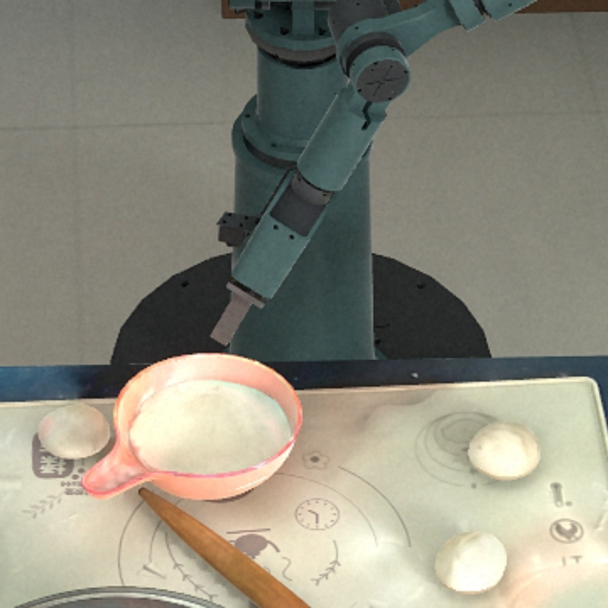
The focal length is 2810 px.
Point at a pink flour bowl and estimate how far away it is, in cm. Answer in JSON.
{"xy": [217, 441], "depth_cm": 256.4}
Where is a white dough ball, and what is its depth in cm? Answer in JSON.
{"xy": [59, 433], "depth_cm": 258.5}
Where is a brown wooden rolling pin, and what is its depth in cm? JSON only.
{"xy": [205, 544], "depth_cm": 248.5}
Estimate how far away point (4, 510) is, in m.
2.552
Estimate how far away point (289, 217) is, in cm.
245.5
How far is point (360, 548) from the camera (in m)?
2.517
